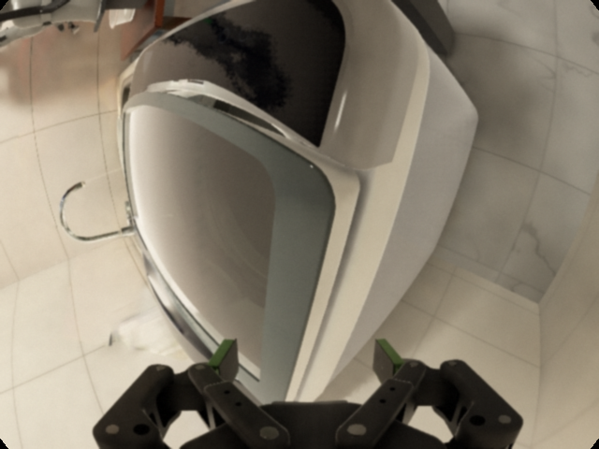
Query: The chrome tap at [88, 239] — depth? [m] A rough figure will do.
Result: 0.69 meters.
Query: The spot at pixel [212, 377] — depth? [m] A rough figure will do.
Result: 0.09 meters.
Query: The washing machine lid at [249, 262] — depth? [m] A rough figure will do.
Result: 0.23 meters.
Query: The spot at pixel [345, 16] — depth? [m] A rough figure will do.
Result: 0.11 meters.
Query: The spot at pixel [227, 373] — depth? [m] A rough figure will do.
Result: 0.12 meters.
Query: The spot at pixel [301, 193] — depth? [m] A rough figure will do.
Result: 0.14 meters.
